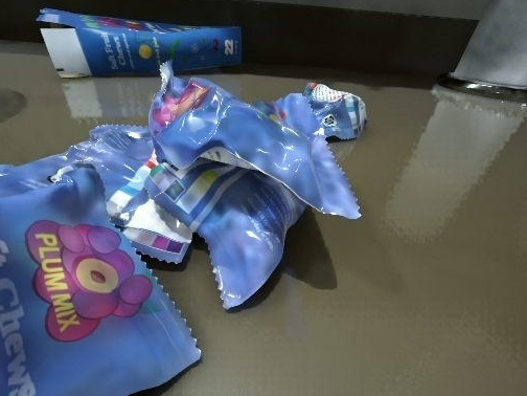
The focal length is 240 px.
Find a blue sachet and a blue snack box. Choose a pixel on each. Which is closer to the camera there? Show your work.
Blue sachet: at (274, 136), depth ≈ 6.6 cm
Blue snack box: at (78, 49), depth ≈ 28.1 cm
Compare the depths: 6.6 < 28.1
Closer to the camera: blue sachet
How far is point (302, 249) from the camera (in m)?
0.095
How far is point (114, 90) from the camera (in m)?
0.262
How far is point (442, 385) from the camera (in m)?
0.061
